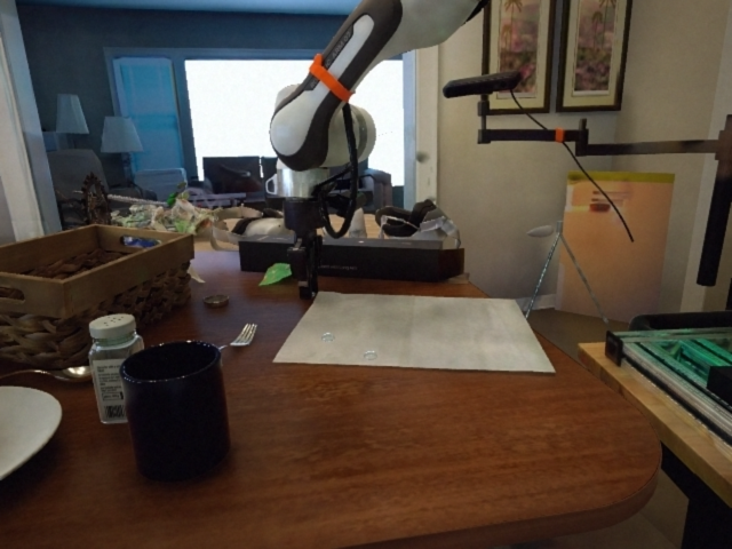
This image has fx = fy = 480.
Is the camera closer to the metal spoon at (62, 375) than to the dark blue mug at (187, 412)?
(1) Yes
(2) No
(2)
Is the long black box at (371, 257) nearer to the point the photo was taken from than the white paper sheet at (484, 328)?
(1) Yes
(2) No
(2)
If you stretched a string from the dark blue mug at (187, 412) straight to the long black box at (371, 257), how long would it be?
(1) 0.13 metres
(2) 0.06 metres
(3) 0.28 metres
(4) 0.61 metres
(4)
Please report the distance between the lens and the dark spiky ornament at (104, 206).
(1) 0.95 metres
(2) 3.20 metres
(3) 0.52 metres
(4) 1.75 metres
(1)
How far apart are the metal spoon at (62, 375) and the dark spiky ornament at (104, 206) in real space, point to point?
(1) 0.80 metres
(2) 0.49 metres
(2)
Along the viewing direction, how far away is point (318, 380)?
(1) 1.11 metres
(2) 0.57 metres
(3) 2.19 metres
(2)
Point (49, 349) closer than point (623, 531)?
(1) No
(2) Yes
(2)
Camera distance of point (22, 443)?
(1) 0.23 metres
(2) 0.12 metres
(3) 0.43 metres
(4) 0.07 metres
(3)
